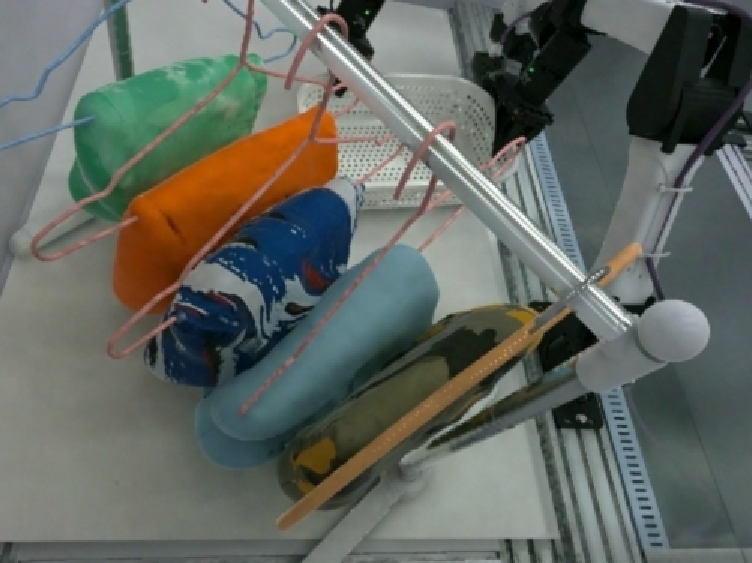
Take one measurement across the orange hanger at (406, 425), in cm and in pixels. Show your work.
Actual span ≈ 35.4 cm
Edges: (277, 526), (640, 245)
Span in pixels = √((640 - 277)² + (526 - 245)²) = 459 px
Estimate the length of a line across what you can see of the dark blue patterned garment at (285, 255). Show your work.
Actual span ≈ 29.2 cm
Edges: (162, 379), (355, 186)
Span in pixels = √((355 - 162)² + (379 - 186)²) = 273 px
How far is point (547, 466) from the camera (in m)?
0.69
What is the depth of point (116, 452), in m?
0.58
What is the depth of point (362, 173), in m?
0.86
